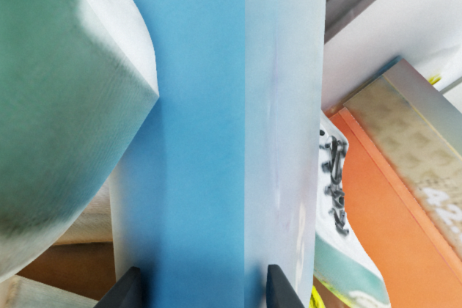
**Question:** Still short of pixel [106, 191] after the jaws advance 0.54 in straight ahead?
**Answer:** Yep.

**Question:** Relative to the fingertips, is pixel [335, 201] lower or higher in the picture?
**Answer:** Higher.

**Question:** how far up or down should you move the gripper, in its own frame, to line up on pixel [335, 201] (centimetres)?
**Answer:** 14.2 cm down.

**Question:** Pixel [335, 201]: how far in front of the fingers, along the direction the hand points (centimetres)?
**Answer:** 21.0 cm.

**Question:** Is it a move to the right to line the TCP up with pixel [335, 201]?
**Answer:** Yep.

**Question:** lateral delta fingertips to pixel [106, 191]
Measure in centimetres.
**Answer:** 4.1 cm to the left.

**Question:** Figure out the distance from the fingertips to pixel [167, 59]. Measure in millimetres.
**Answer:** 66 mm.

